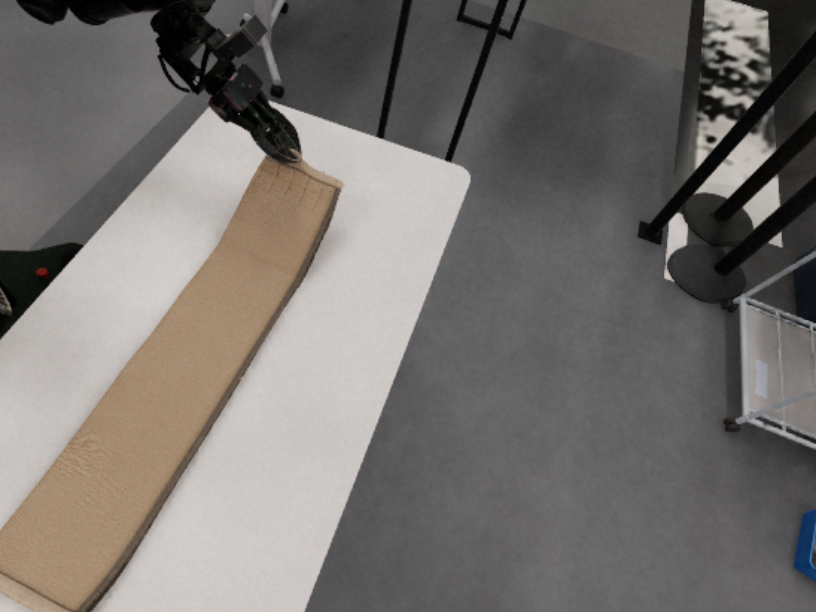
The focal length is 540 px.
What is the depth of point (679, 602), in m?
1.502
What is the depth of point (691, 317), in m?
2.059
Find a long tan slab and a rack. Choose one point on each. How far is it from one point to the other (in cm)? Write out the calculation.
Long tan slab: pixel (262, 255), depth ≈ 96.7 cm
Rack: pixel (766, 367), depth ≈ 186.9 cm
Difference in the image plane ≈ 163.7 cm
Depth difference = 186.9 - 96.7 = 90.2 cm
Total distance = sqrt(difference in the image plane^2 + depth difference^2) = sqrt(163.7^2 + 90.2^2) = 186.9 cm
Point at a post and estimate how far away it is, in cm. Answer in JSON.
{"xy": [724, 271], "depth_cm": 211.3}
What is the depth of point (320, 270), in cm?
98.3
